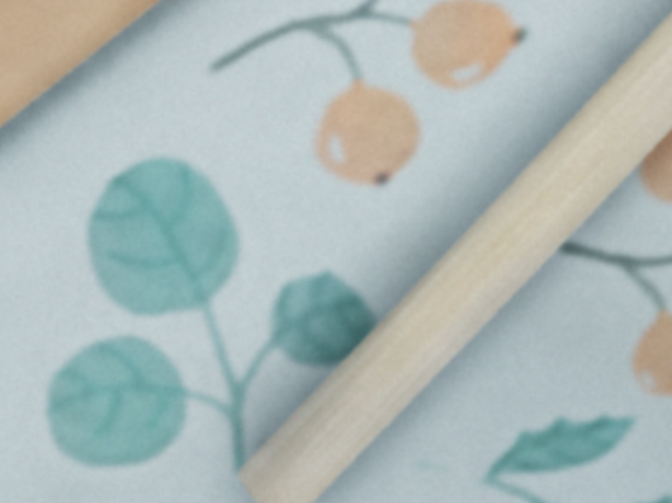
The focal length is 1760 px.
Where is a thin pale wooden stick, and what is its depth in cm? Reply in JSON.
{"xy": [431, 344], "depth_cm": 37.9}
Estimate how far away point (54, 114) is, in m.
0.388
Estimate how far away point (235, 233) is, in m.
0.393
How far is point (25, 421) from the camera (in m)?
0.406
